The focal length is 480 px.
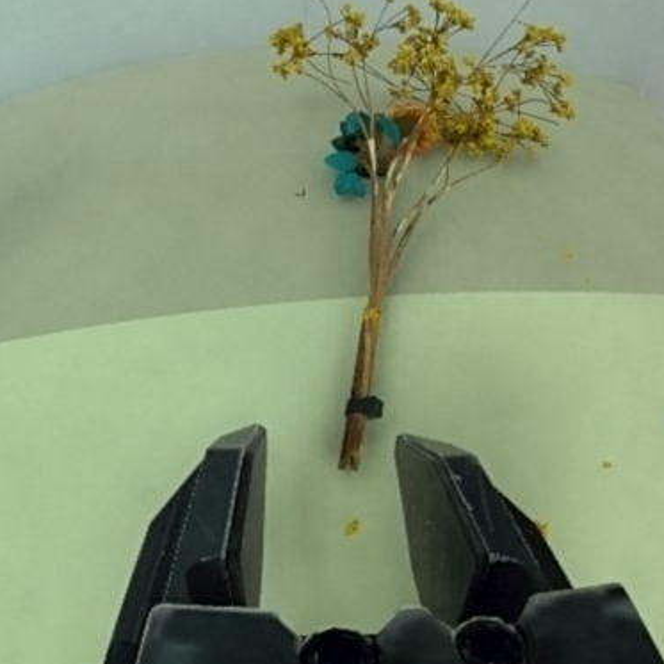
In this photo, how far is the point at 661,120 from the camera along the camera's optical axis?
1.347 feet

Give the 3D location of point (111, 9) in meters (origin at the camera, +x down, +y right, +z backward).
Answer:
(-0.335, -0.209, -0.372)

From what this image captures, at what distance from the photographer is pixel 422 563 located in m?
0.076

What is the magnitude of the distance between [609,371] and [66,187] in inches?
11.56

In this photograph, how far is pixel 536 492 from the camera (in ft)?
0.431

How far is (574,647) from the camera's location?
0.024 metres

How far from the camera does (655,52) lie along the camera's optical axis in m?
0.446

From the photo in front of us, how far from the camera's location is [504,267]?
20.0cm

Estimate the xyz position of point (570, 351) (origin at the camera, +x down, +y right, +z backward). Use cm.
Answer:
(0.5, 9.3, -17.0)

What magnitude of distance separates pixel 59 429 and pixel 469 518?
5.38 inches

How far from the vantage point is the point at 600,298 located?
0.633 ft

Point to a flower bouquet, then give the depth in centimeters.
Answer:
(358, 141), 22.3 centimeters

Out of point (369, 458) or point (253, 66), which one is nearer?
point (369, 458)

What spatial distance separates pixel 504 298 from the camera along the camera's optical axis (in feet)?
0.615

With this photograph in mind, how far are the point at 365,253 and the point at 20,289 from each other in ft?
0.515

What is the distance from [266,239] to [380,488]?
0.398 ft

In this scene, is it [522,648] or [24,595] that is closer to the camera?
[522,648]

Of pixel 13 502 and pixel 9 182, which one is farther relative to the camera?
pixel 9 182
